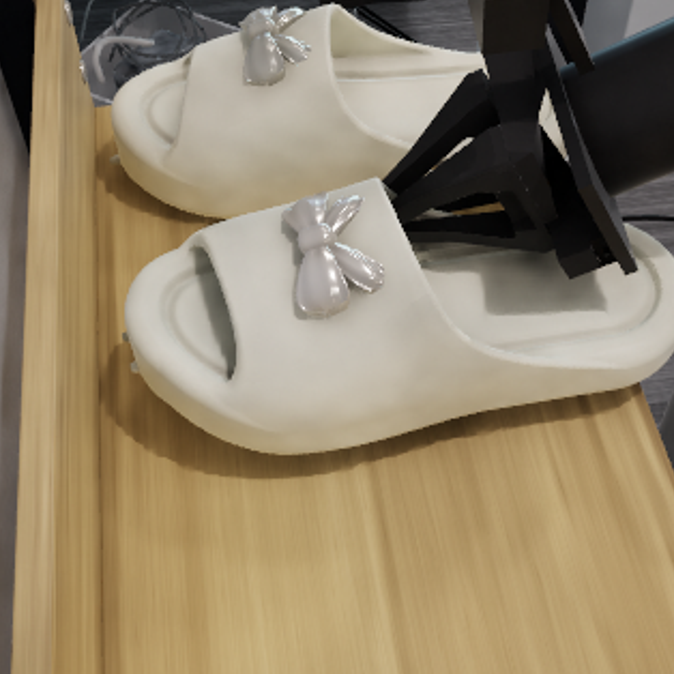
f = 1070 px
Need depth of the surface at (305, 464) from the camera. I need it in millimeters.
460mm.
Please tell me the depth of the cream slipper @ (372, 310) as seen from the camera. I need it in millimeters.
404mm.
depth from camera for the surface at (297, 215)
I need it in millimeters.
417mm.
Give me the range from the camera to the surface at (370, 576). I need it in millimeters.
427mm.
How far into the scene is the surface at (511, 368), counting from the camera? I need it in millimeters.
426mm.
